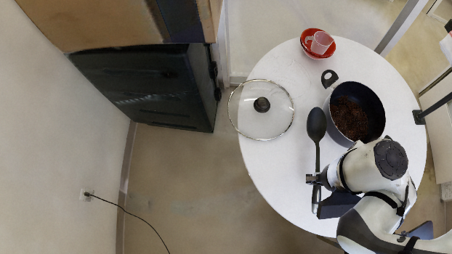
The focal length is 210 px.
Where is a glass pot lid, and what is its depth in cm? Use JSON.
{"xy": [248, 108], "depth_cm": 72.7}
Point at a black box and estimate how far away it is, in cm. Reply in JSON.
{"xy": [185, 80], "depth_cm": 79.7}
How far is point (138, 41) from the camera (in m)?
0.624
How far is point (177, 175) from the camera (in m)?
1.327
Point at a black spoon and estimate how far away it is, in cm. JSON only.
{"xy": [317, 133], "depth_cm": 64.9}
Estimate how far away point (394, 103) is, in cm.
78.1
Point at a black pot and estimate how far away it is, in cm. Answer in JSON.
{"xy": [368, 96], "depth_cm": 71.5}
